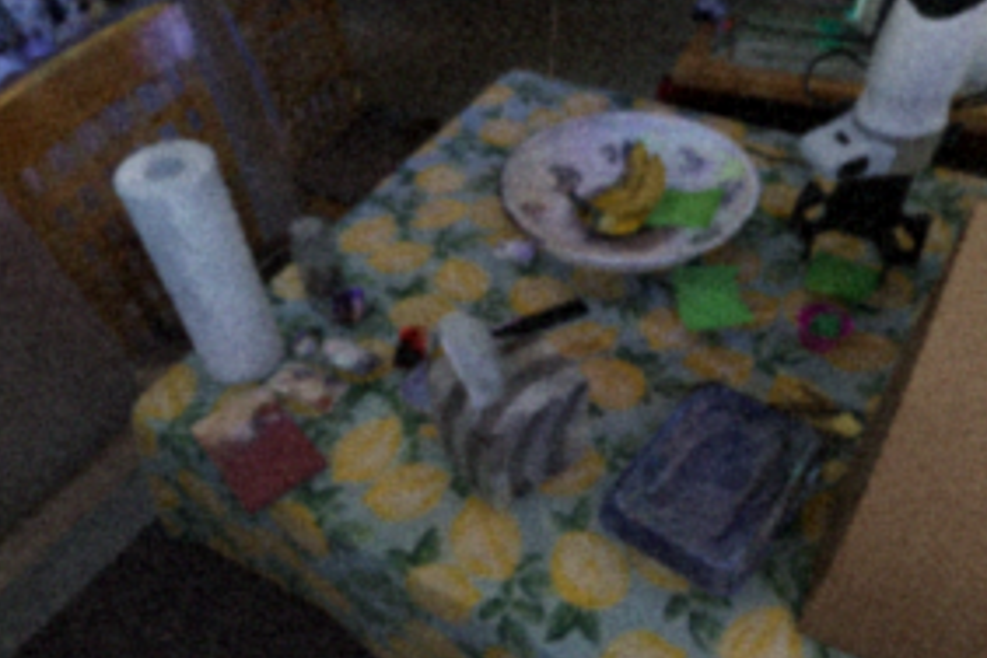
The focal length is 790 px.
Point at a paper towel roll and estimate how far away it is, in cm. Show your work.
Position in the image: (236, 341)
Edge pixels: (152, 147), (265, 374)
Size in the image = sqrt((265 - 152)^2 + (374 - 147)^2) = 254 px
True size ≈ 28.4 cm
Distance = focal length * true size / size in the image = 790 * 28.4 / 254 = 88.3 cm
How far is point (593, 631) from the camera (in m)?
0.728
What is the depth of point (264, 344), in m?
0.947
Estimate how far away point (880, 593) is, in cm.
60.8
